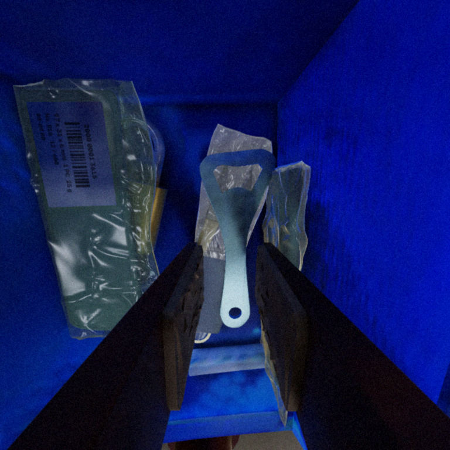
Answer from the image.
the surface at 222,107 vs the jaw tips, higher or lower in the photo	Higher
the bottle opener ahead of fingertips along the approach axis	1.7 centimetres
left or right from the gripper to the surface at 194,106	Left
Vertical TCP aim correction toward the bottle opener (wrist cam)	Up
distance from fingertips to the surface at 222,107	7.4 centimetres
